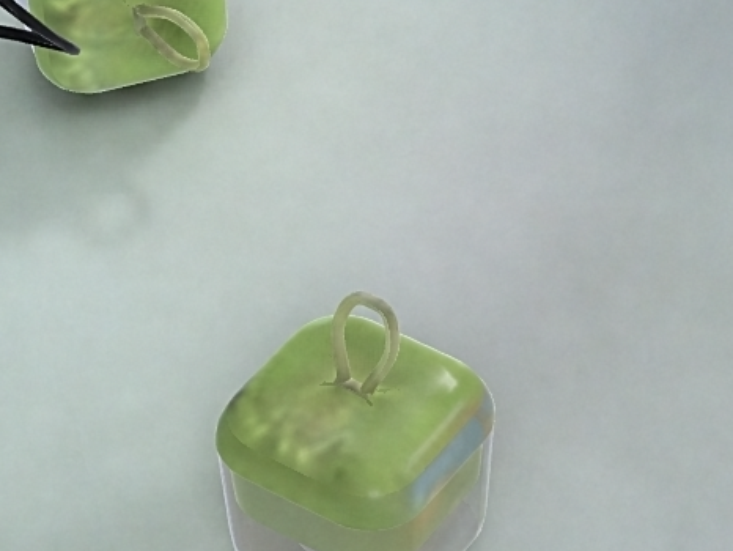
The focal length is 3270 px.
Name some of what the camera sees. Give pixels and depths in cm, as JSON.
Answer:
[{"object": "green case", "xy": [353, 417], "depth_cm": 62.6}]

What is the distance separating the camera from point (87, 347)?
70.5cm

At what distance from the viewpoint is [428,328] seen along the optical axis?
0.71 m

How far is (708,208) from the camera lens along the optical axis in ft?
2.41

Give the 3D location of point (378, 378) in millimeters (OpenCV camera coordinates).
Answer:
(2, 20, 627)

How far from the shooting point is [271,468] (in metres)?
0.62

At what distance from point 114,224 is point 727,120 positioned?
0.14 metres

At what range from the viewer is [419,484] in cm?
62.1

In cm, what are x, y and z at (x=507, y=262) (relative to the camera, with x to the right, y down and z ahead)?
(3.1, -0.3, 72.2)

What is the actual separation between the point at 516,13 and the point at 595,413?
135mm

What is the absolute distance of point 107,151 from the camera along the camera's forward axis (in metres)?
0.75

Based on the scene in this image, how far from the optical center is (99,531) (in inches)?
26.22

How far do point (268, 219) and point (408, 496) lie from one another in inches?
5.12

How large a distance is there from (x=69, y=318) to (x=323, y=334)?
0.289ft

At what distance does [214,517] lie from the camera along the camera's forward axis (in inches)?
26.31
